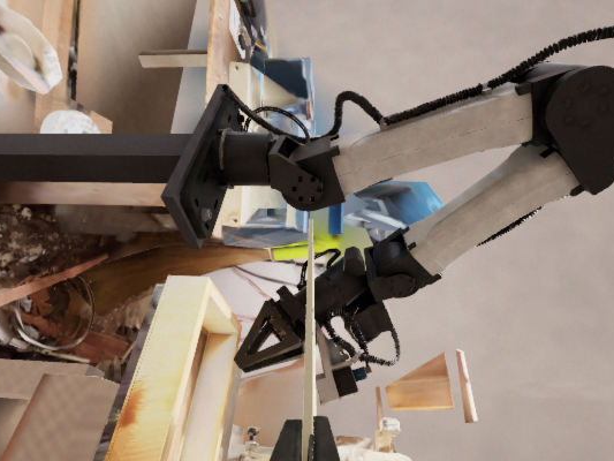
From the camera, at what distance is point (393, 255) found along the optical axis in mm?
415

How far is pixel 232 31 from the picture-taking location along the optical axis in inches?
23.86

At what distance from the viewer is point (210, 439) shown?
35.2cm

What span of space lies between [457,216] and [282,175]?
0.684 feet

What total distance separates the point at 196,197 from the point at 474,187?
31.6 cm

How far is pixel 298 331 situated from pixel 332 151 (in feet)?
0.70

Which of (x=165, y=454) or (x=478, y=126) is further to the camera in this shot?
(x=478, y=126)

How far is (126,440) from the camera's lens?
23.8cm

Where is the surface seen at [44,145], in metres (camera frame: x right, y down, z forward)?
(-0.313, -0.101, 0.382)

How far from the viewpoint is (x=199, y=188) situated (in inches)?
12.57

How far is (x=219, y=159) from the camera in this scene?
34.9 centimetres

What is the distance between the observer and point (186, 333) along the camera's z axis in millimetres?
281

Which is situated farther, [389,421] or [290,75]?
[290,75]

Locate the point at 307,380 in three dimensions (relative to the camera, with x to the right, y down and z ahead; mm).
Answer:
(0, 44, 93)

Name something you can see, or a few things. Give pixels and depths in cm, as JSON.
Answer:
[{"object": "cream panel", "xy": [309, 401], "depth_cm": 8.7}, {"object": "wooden box", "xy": [181, 368], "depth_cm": 26.5}]

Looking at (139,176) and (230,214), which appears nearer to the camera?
(139,176)

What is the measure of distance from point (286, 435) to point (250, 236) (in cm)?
53.4

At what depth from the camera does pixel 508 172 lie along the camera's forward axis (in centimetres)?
35.3
